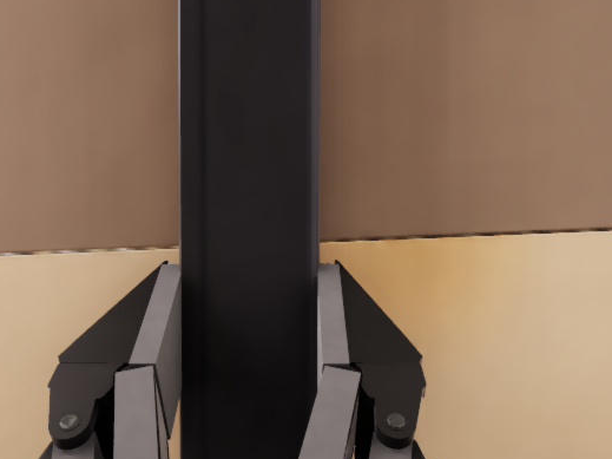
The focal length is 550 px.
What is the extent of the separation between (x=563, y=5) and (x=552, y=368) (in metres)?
0.123

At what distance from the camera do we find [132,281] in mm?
187

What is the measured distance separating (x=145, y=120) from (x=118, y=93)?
1.3cm

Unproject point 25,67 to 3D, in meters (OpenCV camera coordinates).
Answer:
(-0.095, -0.055, 0.182)

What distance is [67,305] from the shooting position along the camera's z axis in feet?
0.613

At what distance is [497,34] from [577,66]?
1.15 inches

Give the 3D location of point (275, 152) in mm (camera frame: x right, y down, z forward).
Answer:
(-8, -21, 147)

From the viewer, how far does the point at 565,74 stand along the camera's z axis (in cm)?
18.6

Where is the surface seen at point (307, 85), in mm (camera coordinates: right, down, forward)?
(0, -39, 146)

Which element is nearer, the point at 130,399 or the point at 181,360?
the point at 130,399

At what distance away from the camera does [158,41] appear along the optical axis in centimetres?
18.2

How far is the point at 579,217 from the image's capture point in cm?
18.9

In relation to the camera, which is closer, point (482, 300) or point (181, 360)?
point (181, 360)

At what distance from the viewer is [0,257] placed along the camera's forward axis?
0.608 feet

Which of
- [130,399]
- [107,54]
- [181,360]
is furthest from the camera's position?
[107,54]

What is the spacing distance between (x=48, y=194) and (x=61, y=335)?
0.048 meters

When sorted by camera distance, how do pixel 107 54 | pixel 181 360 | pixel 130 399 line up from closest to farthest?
pixel 130 399 → pixel 181 360 → pixel 107 54

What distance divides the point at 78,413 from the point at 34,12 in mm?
137

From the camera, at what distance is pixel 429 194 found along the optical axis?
7.37 inches

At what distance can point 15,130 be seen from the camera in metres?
0.183

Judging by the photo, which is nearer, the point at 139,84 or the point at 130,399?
the point at 130,399

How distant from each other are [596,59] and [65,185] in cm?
18.4

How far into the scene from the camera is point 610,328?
0.628ft
